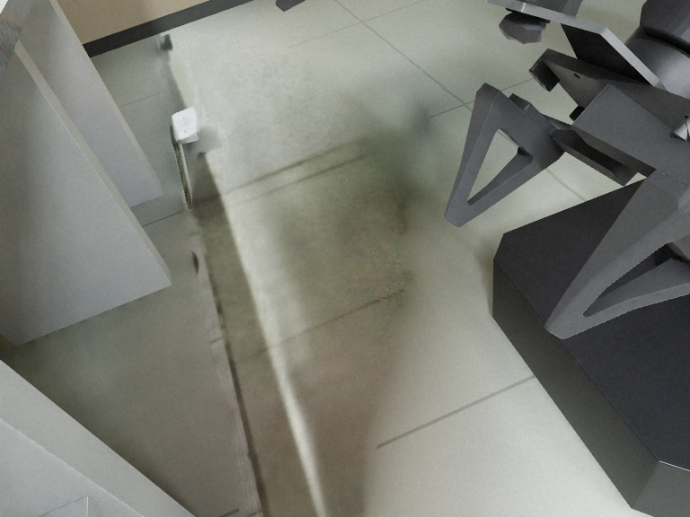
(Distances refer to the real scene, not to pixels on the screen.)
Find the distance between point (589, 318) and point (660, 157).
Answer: 0.073m
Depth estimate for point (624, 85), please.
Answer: 0.211m
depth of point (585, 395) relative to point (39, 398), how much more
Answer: 0.247m
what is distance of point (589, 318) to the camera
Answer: 0.220m
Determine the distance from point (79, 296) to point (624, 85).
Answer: 1.615m
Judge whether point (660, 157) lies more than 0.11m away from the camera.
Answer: yep
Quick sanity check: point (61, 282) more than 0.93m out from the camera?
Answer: yep
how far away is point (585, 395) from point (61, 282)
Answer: 1.398m
